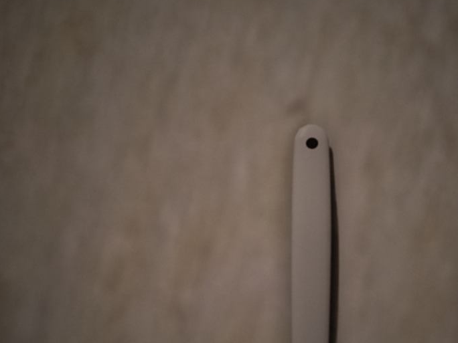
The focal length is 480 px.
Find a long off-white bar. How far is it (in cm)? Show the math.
Location: (315, 304)
Edge pixels: (291, 303), (330, 303)
Span in pixels = 330 - 291 = 39 px
True span ≈ 1.3 cm
Depth = focal length · true span / span in pixels = 480 · 1.3 / 39 = 16.0 cm
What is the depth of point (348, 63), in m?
0.170
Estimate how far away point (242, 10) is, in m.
0.170
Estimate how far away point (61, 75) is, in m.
0.170
